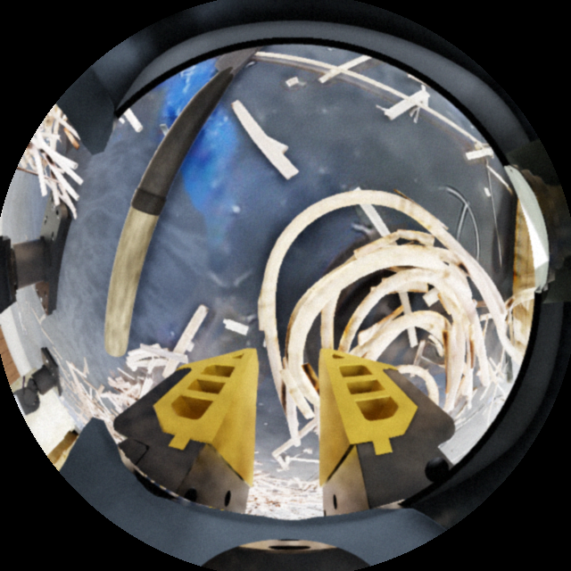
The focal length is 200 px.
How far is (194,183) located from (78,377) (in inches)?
17.33

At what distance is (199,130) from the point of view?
110 mm

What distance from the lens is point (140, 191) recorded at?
0.106 meters

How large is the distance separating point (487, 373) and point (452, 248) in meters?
0.142

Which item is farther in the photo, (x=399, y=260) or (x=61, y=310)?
(x=61, y=310)

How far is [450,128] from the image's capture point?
0.099 m

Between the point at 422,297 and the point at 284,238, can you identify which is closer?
the point at 284,238

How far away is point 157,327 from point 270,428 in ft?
0.530

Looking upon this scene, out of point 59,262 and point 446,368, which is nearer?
point 446,368

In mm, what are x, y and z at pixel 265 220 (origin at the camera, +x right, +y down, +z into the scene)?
(-14, -45, 135)

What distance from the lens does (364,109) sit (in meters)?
0.106

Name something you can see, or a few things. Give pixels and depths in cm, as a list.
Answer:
- offcut strip (185, 343): 15.7 cm
- curved rattan strip (435, 267): 8.7 cm
- wooden handled knife (181, 132): 10.0 cm

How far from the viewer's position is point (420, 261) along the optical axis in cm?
8.6

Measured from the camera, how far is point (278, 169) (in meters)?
0.120

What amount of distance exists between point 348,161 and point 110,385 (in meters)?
0.410

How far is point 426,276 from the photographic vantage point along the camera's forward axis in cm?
9.8

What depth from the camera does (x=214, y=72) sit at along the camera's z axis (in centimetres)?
10.1

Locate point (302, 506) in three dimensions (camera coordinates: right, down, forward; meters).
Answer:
(0.043, 0.541, 0.280)
